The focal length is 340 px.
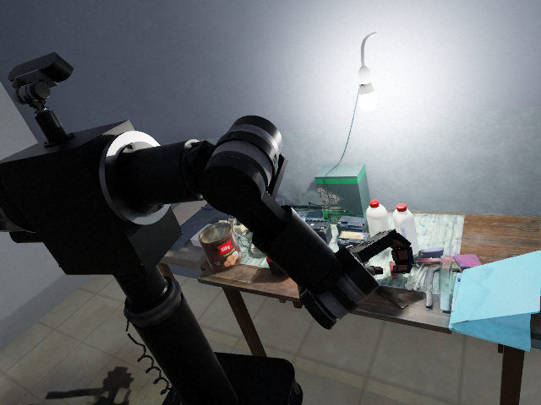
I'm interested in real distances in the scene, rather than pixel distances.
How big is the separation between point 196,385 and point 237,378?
34.3 cm

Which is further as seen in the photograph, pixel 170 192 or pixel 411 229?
pixel 411 229

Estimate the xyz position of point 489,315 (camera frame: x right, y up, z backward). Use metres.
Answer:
(0.572, -0.294, -0.893)

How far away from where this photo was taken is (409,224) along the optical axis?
3.977 feet

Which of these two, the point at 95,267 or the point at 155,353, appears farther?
the point at 155,353

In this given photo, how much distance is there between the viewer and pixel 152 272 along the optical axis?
0.98 m

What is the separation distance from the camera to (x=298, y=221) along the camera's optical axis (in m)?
0.67

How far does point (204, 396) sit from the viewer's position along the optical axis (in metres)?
1.16

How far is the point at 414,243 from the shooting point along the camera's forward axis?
4.106 feet

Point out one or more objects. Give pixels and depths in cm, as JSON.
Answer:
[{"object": "light blue box", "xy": [483, 310], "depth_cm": 92.1}, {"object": "brown biscuit tin", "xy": [229, 249], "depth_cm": 147.1}, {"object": "dark flat metal bar", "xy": [397, 299], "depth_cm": 111.2}, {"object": "blue-grey rounded block", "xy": [435, 254], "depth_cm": 122.5}, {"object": "long flat blade", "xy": [445, 305], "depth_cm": 104.0}]

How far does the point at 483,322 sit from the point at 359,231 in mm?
534

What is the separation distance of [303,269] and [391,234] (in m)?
0.55

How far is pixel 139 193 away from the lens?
2.414ft

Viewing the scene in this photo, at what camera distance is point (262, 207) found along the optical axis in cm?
63.9

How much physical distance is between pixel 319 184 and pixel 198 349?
821 mm

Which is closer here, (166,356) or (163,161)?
(163,161)

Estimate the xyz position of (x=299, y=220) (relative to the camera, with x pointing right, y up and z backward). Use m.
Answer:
(0.057, -0.036, -0.674)

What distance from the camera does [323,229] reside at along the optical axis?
1.43 meters
